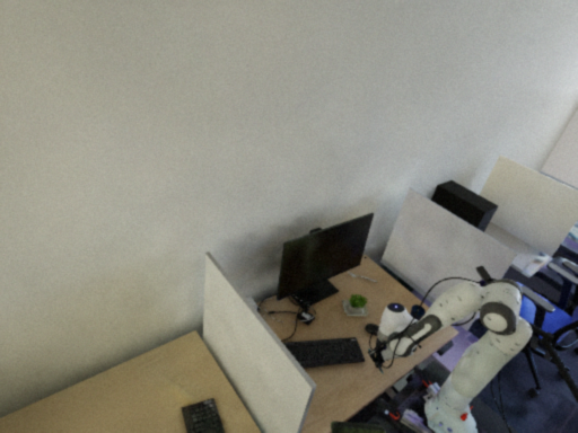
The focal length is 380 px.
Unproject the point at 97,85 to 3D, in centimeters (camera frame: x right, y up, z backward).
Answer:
(-55.0, 37.8, -110.0)

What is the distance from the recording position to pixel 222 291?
157.4 centimetres

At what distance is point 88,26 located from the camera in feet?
3.316

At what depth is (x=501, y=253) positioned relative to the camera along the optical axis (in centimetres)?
206.9

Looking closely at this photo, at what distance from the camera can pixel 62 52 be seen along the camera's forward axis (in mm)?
1007

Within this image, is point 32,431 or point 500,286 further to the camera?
point 32,431

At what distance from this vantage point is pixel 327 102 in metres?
1.706

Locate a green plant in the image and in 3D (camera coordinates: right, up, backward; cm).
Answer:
(361, 309), at (40.8, -52.2, -214.7)

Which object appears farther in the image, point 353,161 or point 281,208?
point 353,161

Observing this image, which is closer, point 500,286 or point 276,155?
point 500,286

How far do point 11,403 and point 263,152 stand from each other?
4.712 feet

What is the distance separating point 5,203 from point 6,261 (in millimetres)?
213

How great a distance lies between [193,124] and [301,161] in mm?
612

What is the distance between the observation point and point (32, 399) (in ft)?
5.224

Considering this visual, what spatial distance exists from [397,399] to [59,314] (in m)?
1.476

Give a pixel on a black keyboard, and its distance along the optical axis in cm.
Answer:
[316, 348], 190.1 cm

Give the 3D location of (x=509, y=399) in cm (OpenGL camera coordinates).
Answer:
(159.1, -132.2, -276.0)

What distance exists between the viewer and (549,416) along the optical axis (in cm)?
269.7

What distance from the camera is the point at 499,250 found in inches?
81.70

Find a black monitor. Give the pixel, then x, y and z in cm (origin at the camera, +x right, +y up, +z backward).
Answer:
(301, 258), at (6.5, -21.2, -192.1)
